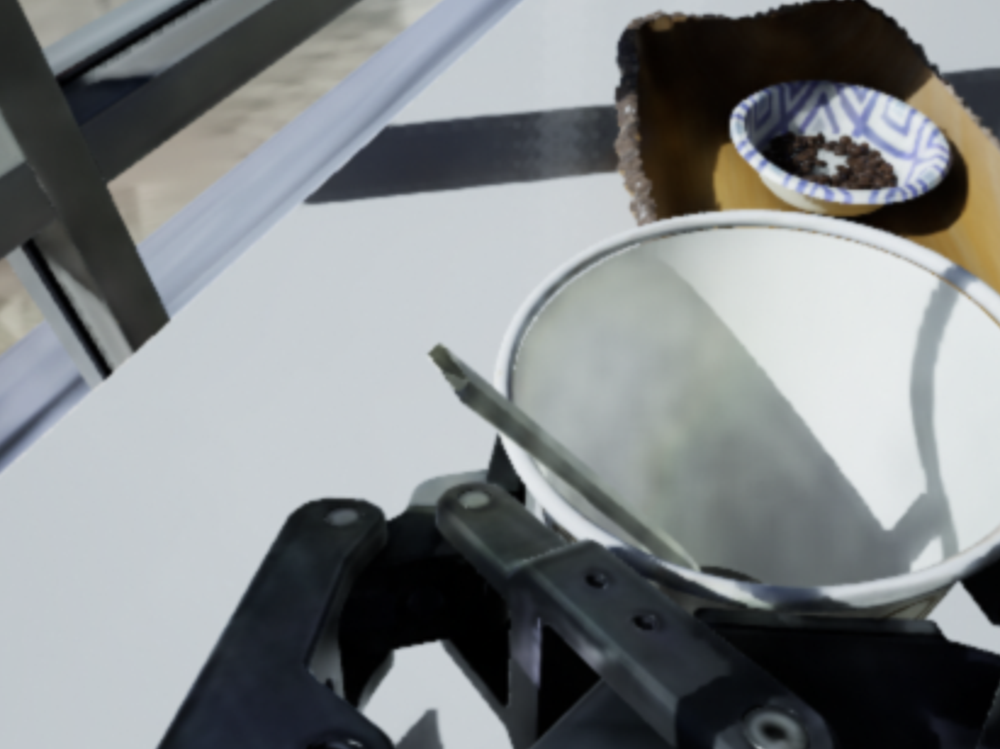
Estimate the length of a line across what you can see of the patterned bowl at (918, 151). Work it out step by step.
Real span ~ 14.8 cm
Edges: (735, 148), (948, 148)
Span in the image = 948 - 735 = 213 px
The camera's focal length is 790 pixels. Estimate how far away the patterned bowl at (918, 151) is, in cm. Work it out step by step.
Depth = focal length * real span / span in the image = 790 * 14.8 / 213 = 54.9 cm
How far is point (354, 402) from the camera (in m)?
0.463
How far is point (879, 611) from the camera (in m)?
0.108
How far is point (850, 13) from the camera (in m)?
0.620
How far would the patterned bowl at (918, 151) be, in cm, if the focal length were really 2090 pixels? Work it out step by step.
Depth = focal length * real span / span in the image = 2090 * 14.8 / 213 = 145.2 cm
